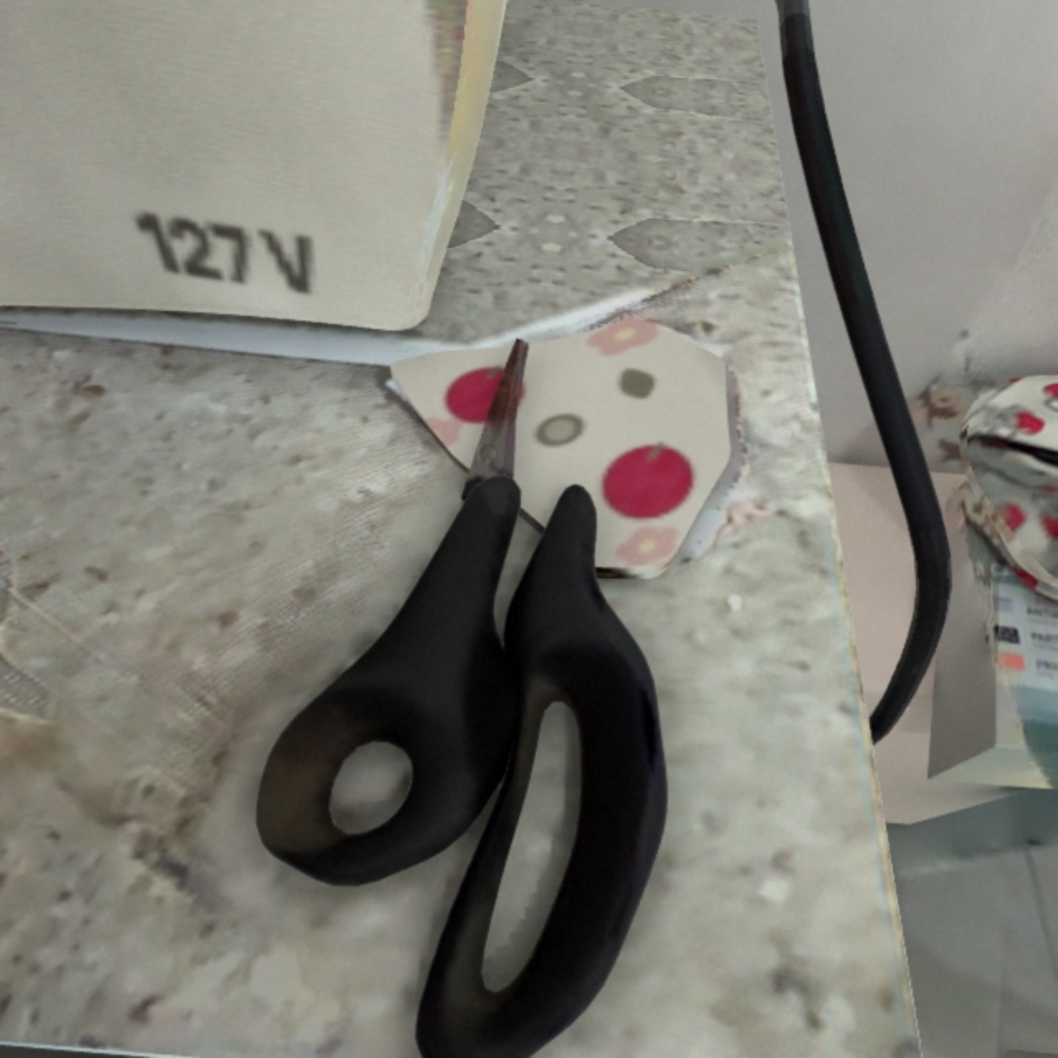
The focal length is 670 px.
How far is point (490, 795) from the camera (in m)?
0.113
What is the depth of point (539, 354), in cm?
17.3
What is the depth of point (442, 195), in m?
0.129
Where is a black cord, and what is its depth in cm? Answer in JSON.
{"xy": [865, 314], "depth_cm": 11.0}
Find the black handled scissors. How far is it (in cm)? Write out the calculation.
Position in the image: (440, 655)
Edges: (375, 641), (666, 814)
Apparent span = √((666 − 375)² + (814 − 641)²) = 339 px
True span ≈ 5.9 cm
Distance from the camera = focal length × true span / apparent span = 670 × 5.9 / 339 = 11.7 cm
